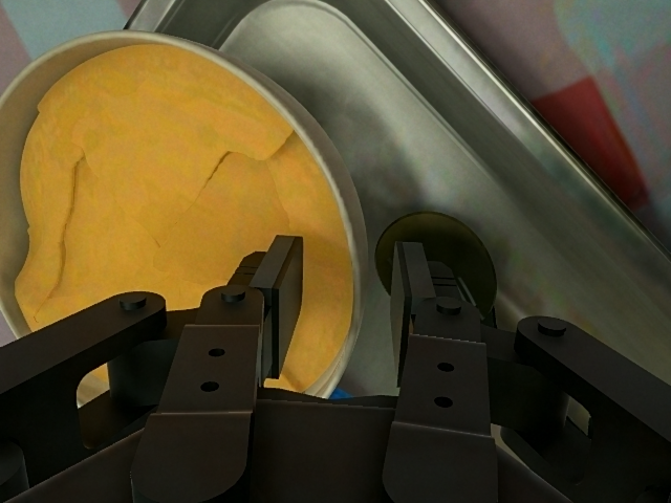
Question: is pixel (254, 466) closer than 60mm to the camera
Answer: No

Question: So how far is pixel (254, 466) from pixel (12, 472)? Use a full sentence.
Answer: The vector from pixel (254, 466) to pixel (12, 472) has a length of 35mm.

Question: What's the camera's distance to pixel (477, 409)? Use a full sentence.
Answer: The distance between the lens and pixel (477, 409) is 80mm.

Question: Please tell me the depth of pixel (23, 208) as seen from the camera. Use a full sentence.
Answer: Pixel (23, 208) is at a depth of 193mm.

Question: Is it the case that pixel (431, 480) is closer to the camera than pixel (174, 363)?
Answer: Yes

